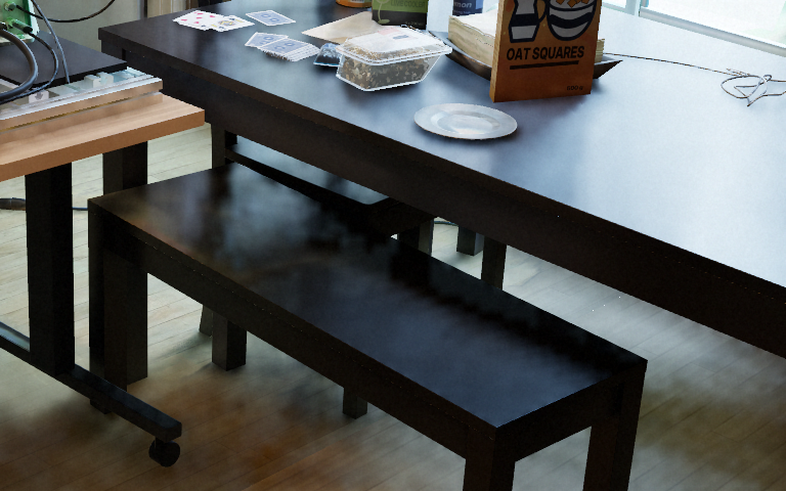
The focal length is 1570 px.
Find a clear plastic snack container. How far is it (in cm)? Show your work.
Location: (398, 62)
Endpoints: (338, 66), (449, 46)
Size in the image = √((449 − 338)² + (66 − 46)²) = 113 px
True size ≈ 19.6 cm
Distance = focal length × true size / size in the image = 1570 × 19.6 / 113 = 272.3 cm
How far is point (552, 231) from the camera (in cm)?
231.8
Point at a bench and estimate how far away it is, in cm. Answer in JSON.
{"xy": [514, 396], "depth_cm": 235.0}
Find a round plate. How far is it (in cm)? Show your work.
Location: (474, 117)
Endpoints: (413, 118), (516, 124)
Size in the image = √((516 − 413)² + (124 − 118)²) = 103 px
True size ≈ 16.8 cm
Distance = focal length × true size / size in the image = 1570 × 16.8 / 103 = 256.1 cm
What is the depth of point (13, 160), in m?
2.344
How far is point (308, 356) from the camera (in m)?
2.568
